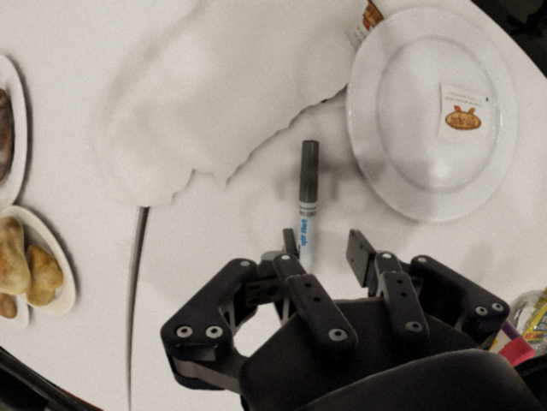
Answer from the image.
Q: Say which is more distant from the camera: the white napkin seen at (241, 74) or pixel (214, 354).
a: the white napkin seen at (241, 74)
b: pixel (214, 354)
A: a
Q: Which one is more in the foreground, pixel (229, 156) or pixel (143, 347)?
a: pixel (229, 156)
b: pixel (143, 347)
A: a
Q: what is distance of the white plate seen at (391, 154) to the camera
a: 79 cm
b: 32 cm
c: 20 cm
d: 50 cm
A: c
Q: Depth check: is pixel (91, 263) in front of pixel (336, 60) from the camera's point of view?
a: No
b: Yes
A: a
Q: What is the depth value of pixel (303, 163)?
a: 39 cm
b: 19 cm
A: b
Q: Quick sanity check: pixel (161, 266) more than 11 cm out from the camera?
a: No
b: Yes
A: b
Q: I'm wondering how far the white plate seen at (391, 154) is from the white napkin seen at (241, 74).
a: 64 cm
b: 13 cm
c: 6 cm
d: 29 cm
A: b
